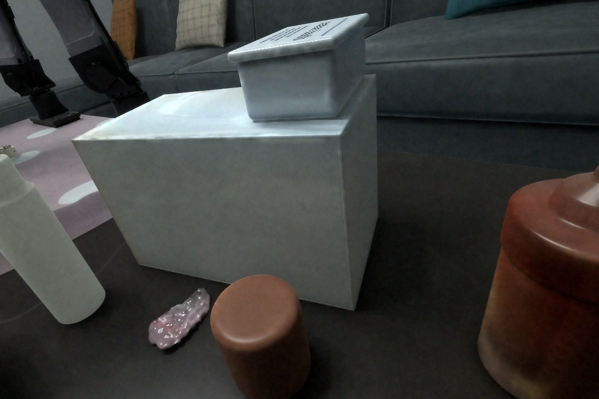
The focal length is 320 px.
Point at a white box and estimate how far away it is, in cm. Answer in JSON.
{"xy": [273, 175], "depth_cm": 16.4}
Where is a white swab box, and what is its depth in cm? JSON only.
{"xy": [324, 54], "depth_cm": 13.9}
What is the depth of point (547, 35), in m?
0.686
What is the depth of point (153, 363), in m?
0.195
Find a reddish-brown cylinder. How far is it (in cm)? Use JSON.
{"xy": [272, 345], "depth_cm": 13.7}
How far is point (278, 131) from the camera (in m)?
0.154
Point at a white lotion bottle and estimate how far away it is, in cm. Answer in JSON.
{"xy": [40, 241], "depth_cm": 20.2}
